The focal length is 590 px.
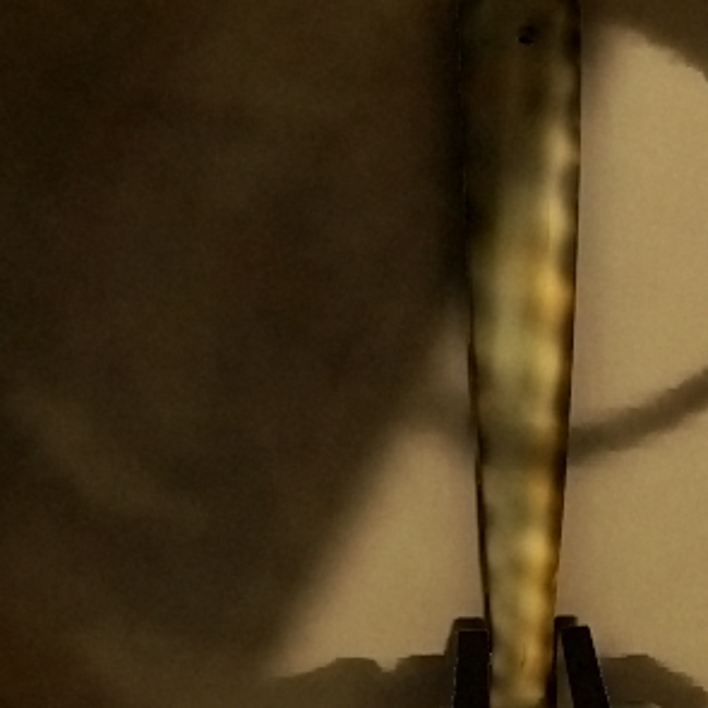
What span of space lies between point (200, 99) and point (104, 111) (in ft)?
0.102

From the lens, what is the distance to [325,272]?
13.7 cm

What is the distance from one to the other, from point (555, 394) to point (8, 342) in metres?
0.154

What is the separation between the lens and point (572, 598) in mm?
136

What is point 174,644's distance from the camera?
0.541 feet

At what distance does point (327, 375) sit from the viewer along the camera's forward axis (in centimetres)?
14.0

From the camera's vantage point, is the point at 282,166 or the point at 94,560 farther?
the point at 94,560

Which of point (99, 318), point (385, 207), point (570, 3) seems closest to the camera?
point (570, 3)

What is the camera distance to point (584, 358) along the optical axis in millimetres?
127

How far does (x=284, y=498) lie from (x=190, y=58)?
11.4cm

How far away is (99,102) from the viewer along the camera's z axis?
0.474ft

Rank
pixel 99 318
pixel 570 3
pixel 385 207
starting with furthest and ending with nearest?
pixel 99 318
pixel 385 207
pixel 570 3

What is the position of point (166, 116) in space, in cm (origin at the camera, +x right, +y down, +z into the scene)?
(-5.1, -5.8, 14.0)

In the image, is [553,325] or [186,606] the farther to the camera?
[186,606]

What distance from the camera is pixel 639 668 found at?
0.136 m

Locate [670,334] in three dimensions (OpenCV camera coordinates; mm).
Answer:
(72, -3, 122)

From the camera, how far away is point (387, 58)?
12.6 centimetres

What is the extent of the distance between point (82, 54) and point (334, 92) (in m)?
0.080

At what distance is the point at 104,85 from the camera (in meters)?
0.143

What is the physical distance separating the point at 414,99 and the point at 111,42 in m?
0.090

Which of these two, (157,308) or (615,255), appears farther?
(157,308)

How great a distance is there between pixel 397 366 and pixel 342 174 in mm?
46

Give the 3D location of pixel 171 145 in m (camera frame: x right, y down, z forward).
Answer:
(-0.049, -0.051, 0.141)
